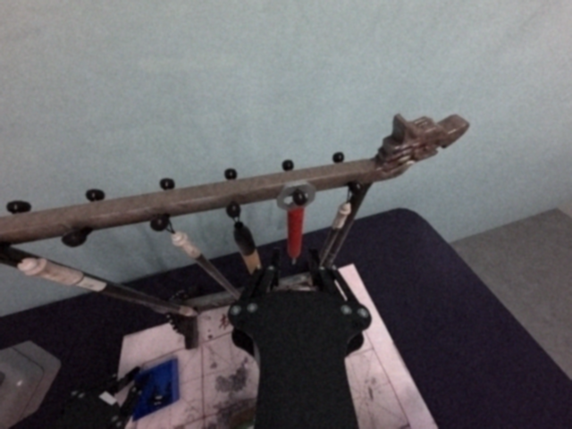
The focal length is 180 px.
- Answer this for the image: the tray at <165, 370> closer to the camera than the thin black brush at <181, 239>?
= no
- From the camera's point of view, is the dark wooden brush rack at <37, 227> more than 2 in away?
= yes
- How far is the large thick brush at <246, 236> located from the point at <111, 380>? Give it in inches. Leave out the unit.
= 14.6
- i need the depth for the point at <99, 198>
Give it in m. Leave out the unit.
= 0.115
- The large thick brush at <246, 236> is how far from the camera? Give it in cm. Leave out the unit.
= 13.3
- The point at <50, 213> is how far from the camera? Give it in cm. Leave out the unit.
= 10.2
